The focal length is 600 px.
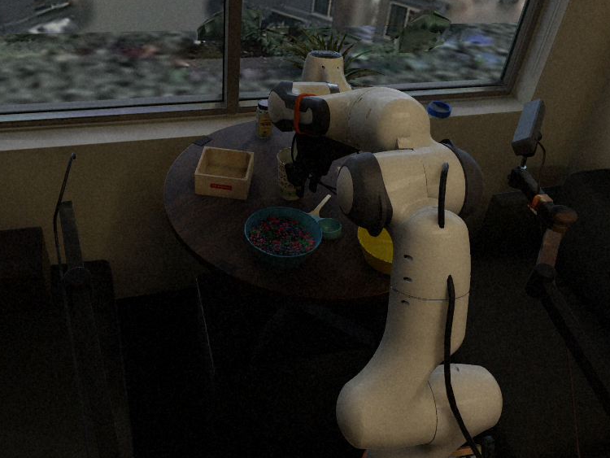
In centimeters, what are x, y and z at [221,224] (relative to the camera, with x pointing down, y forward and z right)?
(-1.0, 143.4, -19.9)

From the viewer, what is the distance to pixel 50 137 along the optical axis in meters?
2.017

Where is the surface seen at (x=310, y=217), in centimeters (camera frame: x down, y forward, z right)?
(-2.6, 139.2, 1.2)

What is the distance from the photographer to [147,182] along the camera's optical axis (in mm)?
2182

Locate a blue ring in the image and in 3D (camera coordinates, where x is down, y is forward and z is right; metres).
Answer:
(429, 110), at (-0.473, 2.398, 0.494)

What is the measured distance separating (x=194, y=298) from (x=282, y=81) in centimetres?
164.4

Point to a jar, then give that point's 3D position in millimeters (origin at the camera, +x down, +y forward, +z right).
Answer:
(263,121), at (-306, 1717, -119)

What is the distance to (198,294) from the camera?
1936mm

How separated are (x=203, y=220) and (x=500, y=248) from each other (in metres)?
1.544

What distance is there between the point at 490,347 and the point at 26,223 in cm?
170.2

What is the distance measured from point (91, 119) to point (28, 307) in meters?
0.666

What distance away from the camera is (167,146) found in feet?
6.916

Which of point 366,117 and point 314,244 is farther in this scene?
point 314,244

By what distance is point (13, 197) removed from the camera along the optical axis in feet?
6.753

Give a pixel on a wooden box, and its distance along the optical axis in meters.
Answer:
(233, 180), 1.481 meters

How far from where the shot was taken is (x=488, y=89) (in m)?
2.548

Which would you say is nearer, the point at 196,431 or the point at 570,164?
the point at 196,431

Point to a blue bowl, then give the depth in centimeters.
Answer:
(317, 235), 136.2 centimeters

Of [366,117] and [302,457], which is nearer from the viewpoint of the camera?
[366,117]

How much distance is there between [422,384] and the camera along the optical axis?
32.58 inches

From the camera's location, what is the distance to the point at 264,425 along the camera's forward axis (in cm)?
190.2

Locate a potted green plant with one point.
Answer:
(355, 75)
